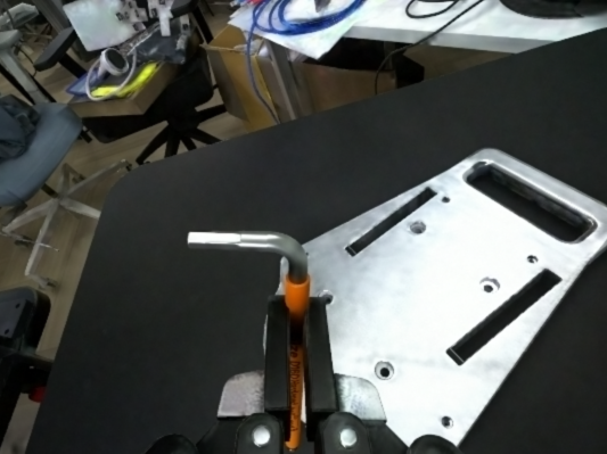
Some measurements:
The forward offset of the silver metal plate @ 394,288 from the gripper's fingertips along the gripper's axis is 10.7 cm.
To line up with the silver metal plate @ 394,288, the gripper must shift right.
